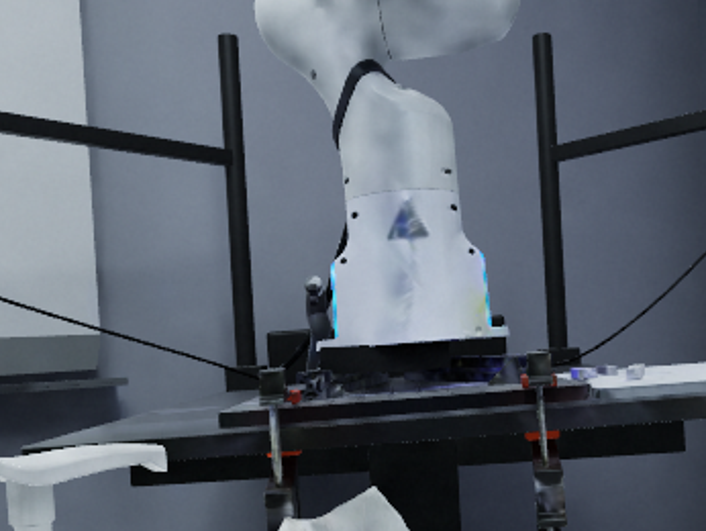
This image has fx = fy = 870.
Q: I want to know how far the surface at (374, 109) is from the camera. (in m) Roughly is fine.
A: Roughly 0.8 m from the viewpoint.
Q: what depth is the surface at (31, 170) at
(in m) Roughly is fine.
A: 1.5 m.
Q: Check whether the distance from the camera to the surface at (411, 152) is below 0.4 m. Reply YES or NO.
A: NO
Q: Let me know the depth of the surface at (103, 401). (in m) Roughly is fine.
A: Approximately 1.5 m.
Q: Can you tell how far the surface at (147, 360) is from the camera? (in m) Roughly is fine.
A: About 1.6 m from the camera.
Q: How far does the camera sit from the surface at (184, 197)? (in m) Roughly is fine.
A: About 1.7 m.
